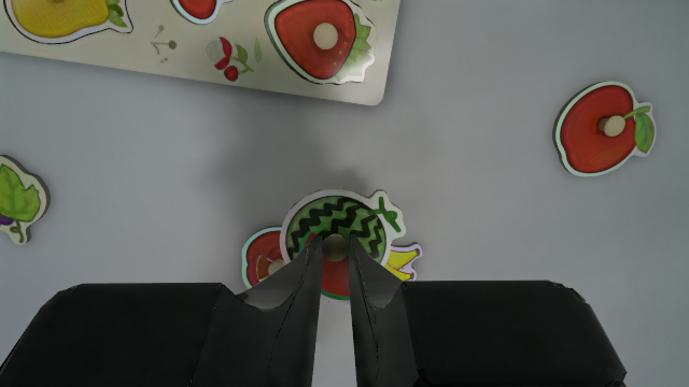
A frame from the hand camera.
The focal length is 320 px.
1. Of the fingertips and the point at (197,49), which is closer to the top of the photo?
the point at (197,49)
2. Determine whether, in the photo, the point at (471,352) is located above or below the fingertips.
below
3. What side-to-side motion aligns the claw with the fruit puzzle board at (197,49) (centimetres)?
left by 7.7 centimetres
